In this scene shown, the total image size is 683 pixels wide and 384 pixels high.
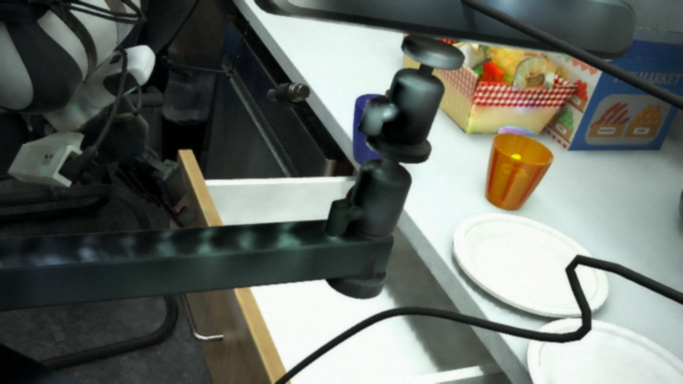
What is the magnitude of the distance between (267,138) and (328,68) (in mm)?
194

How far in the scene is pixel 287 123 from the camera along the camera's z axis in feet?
3.996

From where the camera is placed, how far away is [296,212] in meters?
1.041

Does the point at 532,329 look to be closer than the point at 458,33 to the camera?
No

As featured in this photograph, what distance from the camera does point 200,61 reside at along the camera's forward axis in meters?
2.274

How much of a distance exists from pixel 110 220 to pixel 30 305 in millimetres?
1957

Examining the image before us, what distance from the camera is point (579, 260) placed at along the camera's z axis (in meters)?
0.294

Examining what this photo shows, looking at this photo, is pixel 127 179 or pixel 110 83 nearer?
pixel 110 83

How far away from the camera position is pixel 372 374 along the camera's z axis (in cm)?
85.7

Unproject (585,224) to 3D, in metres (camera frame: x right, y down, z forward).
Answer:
(0.320, 0.043, 0.946)

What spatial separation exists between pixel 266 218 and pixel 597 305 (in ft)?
1.530

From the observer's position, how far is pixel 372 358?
0.880 m

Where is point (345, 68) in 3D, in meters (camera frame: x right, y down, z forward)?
(0.007, -0.210, 1.233)

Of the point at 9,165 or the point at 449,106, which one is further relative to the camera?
the point at 9,165

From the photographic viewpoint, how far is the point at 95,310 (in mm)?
1848

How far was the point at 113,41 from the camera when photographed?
2.219 ft

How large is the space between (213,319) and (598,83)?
66.8 centimetres

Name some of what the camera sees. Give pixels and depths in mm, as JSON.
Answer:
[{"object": "orange plastic cup", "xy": [522, 174], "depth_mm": 889}, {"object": "chair", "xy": [20, 199], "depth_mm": 1424}]
